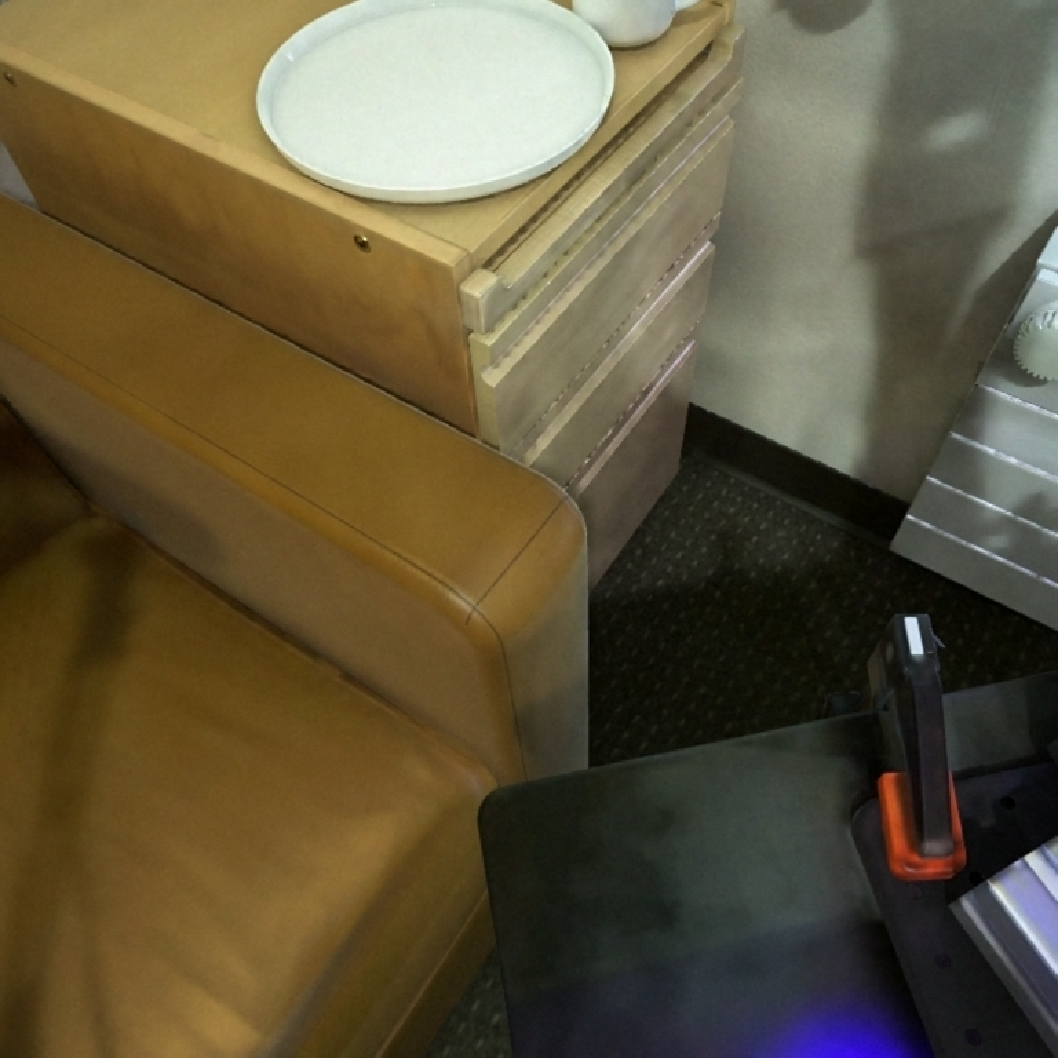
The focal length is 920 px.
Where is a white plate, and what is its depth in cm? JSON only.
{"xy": [424, 139], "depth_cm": 66.5}
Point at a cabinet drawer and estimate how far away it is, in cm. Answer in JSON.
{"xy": [655, 327], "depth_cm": 92.4}
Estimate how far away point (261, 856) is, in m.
0.657
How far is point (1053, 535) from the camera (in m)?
0.950
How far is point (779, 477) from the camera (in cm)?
132.2
